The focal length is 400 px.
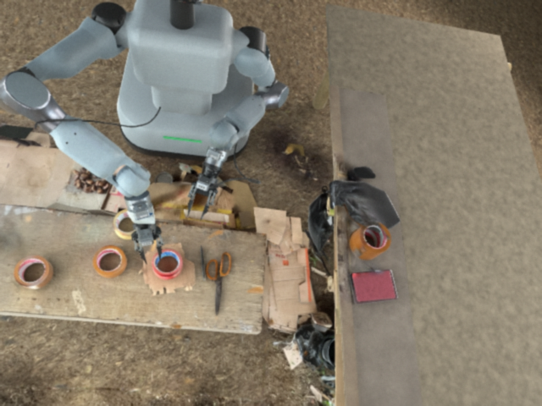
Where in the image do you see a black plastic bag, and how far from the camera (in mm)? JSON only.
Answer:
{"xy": [307, 332], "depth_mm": 1667}

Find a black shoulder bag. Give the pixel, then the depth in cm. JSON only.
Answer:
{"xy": [321, 232], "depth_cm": 149.1}

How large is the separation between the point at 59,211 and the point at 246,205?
78.3 cm

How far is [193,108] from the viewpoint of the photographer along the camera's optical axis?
145.3 centimetres

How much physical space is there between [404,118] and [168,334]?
1.25m

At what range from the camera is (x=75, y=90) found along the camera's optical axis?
195.7 cm

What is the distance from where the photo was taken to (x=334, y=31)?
66.04 inches

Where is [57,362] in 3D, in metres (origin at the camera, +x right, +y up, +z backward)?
(-0.786, -0.587, -1.482)

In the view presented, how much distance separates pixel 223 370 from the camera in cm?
158.0

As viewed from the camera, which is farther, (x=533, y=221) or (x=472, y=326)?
(x=533, y=221)

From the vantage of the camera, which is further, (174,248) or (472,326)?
(174,248)

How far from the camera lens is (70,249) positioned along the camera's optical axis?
1395 mm

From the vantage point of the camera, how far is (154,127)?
1.66 metres

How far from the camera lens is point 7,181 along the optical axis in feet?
5.62

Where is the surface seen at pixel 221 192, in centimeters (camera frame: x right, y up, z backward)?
(-23.3, 5.0, -189.4)

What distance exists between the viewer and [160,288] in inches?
54.95

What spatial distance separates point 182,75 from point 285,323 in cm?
106.5

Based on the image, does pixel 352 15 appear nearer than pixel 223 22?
No

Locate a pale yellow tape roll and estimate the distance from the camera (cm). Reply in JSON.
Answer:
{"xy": [119, 233], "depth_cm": 140.4}

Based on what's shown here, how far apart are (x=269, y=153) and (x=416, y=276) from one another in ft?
3.26
